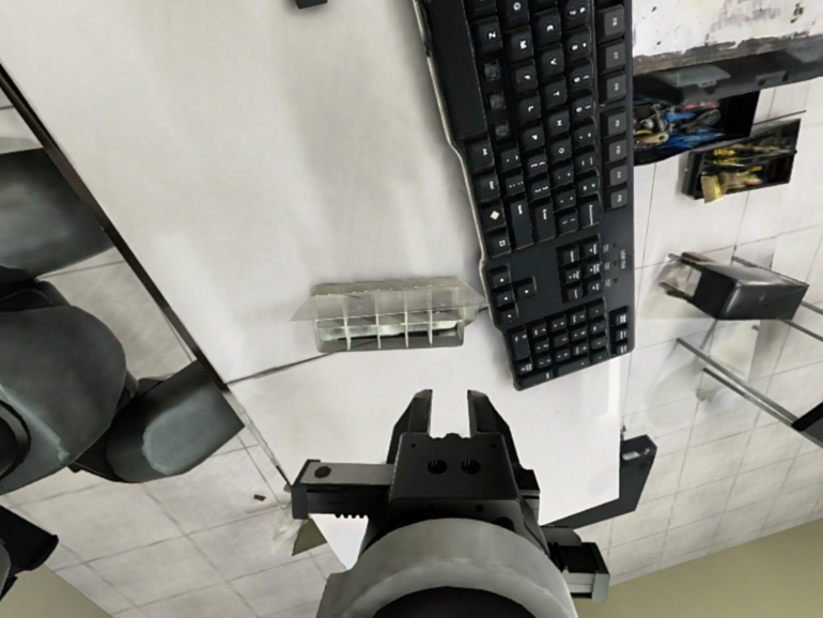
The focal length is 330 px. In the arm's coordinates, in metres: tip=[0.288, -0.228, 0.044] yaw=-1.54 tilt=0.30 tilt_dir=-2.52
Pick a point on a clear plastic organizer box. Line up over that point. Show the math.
Clear plastic organizer box: pixel (398, 308)
Spot straight below the gripper: (425, 301)
Offset right in the picture ≈ -0.025 m
Offset up in the picture ≈ 0.037 m (as if seen from straight overhead; perspective puts the point's pixel below the landing spot)
Picture right, in the arm's axes = (cos(yaw), sin(yaw)) = (cos(-1.54), sin(-1.54)) = (0.031, -1.000)
Picture up, in the arm's axes = (-sin(yaw), cos(yaw)) = (1.000, 0.031)
Move = offset right × picture right + offset up × picture up = -0.025 × (0.031, -1.000) + 0.037 × (1.000, 0.031) = (0.036, 0.026) m
New position = tip + move = (0.288, -0.228) + (0.036, 0.026) = (0.324, -0.202) m
Length of the move = √(0.036² + 0.026²) = 0.044 m
Lined up already (within 0.02 m)? 0.044 ≥ 0.02, so no
